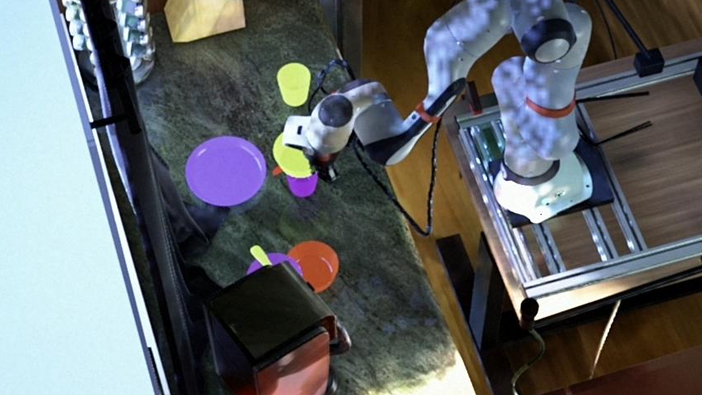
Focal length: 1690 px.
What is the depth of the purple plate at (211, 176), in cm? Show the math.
True size ≈ 18.6 cm
Edges: (185, 170), (266, 170)
Size in the image = 266 − 185 = 81 px
Depth = focal length × true size ÷ size in the image = 1690 × 18.6 ÷ 81 = 388.1 cm
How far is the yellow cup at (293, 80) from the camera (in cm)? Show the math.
True size ≈ 10.1 cm
Edges: (293, 63), (293, 106)
Size in the image = 106 − 63 = 43 px
Depth = focal length × true size ÷ size in the image = 1690 × 10.1 ÷ 43 = 397.0 cm
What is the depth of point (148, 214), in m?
2.90
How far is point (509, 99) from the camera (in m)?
3.60
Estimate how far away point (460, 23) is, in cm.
328.7
